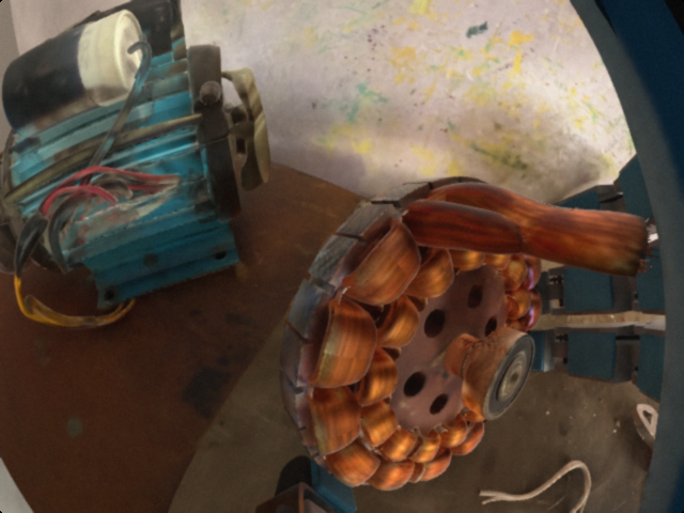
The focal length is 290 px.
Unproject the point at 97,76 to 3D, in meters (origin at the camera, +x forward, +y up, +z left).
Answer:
(0.067, 0.066, 0.090)

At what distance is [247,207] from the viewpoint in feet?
0.808

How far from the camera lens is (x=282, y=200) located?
256 mm

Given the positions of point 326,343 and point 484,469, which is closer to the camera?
point 326,343

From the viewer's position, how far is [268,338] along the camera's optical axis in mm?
167

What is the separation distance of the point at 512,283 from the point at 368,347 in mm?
74

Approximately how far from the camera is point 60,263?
9.5 centimetres

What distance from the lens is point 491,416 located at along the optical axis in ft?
0.257

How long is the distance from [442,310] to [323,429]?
0.054 m

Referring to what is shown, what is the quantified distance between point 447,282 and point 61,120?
162mm

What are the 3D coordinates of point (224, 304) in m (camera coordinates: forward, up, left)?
(0.182, -0.032, 0.078)

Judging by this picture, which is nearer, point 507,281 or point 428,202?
point 428,202

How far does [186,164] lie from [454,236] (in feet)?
0.432

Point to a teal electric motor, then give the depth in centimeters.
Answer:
[104,142], 9.1 centimeters

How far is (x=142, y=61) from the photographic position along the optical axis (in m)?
0.075

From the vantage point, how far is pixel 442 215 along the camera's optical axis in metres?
0.067

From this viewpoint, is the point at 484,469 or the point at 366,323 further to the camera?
the point at 484,469

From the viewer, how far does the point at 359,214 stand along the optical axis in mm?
84

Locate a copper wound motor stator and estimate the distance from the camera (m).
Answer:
(387, 354), 0.084 m
